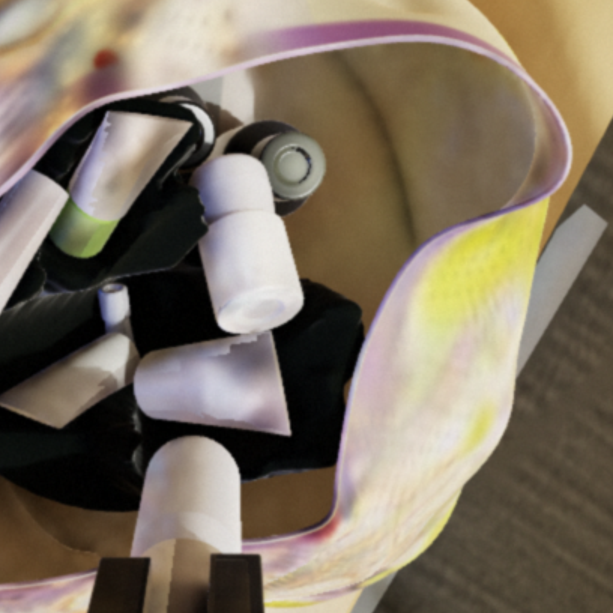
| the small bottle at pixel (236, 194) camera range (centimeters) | 25.5 |
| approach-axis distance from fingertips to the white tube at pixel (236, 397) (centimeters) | 9.3 |
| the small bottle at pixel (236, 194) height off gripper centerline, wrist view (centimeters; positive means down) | -5.3 |
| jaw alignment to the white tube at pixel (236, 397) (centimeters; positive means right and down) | 1.0, -0.5 |
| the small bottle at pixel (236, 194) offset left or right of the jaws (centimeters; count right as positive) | 1.0 |
